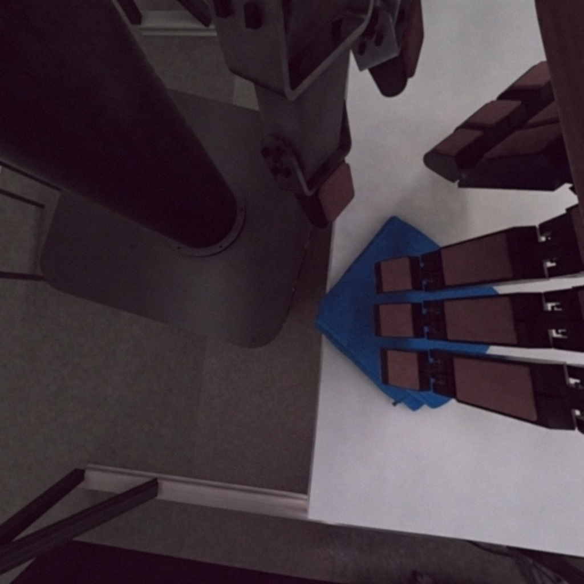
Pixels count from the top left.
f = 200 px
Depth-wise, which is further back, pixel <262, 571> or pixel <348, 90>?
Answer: Pixel <262, 571>.
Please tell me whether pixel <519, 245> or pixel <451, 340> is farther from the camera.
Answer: Pixel <451, 340>.
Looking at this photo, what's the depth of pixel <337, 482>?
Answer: Around 8.4 inches.
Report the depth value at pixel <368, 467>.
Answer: Around 8.4 inches.
